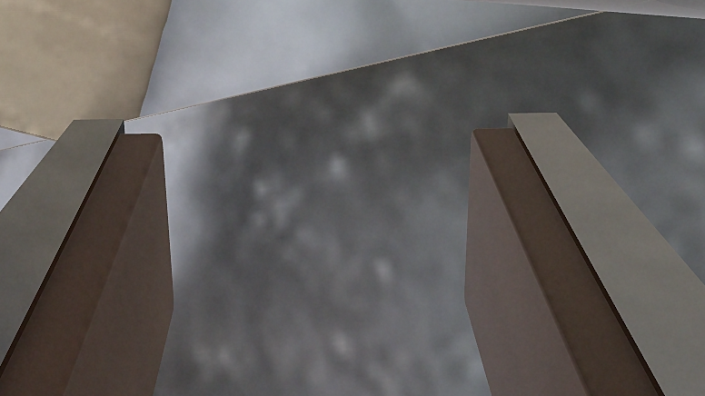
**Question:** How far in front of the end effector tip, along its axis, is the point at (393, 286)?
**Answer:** ~8.9 centimetres

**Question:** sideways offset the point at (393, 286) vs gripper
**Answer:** 1.3 centimetres right

